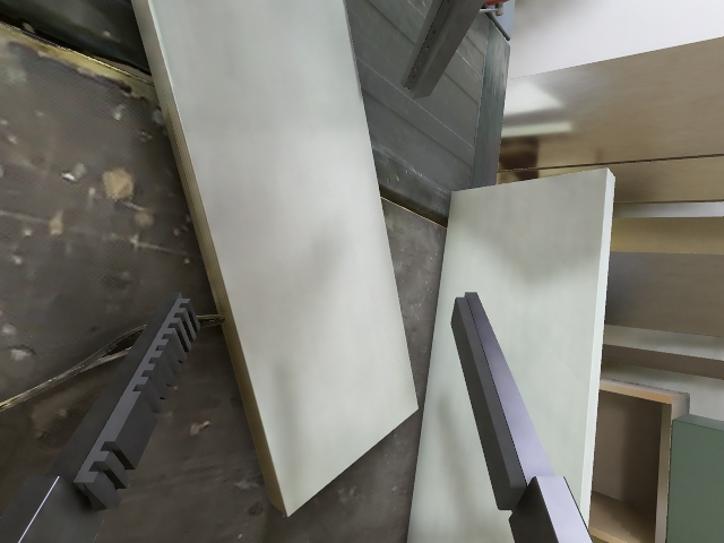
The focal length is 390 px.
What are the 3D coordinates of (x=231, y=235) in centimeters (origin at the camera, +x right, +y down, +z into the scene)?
(-6.5, -1.8, 19.2)

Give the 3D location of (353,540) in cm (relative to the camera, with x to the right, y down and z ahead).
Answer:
(-0.6, 19.5, 28.0)

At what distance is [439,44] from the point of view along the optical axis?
0.177 m

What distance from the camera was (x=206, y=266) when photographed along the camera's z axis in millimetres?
200

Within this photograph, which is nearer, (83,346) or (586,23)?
(83,346)

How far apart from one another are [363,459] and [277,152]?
0.223m

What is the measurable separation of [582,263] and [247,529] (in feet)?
0.883

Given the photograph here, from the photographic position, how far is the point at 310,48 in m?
0.223

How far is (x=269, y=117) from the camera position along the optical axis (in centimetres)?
20.6

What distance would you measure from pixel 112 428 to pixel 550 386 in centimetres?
26.1

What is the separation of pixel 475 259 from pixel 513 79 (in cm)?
139.0

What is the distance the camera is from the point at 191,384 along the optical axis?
0.658ft

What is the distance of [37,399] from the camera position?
158 mm

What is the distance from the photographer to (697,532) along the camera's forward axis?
32.74 inches

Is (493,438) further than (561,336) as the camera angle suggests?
No

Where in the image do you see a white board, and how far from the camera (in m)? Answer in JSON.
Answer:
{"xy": [303, 249], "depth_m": 0.222}

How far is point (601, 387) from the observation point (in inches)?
39.37

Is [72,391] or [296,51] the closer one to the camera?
[72,391]
